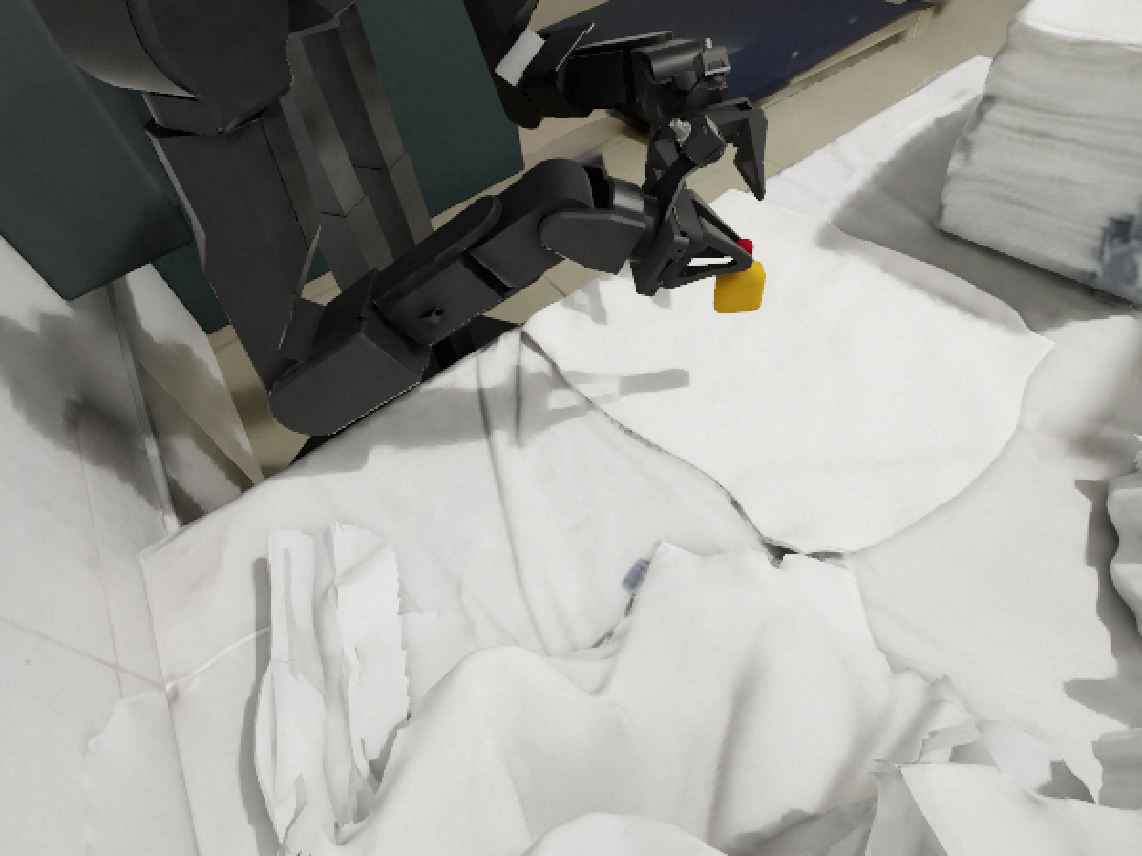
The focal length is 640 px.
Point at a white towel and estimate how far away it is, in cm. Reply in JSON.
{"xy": [340, 675], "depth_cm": 53.5}
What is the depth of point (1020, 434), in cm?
59.3
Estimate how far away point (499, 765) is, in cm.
43.2
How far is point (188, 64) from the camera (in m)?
0.402
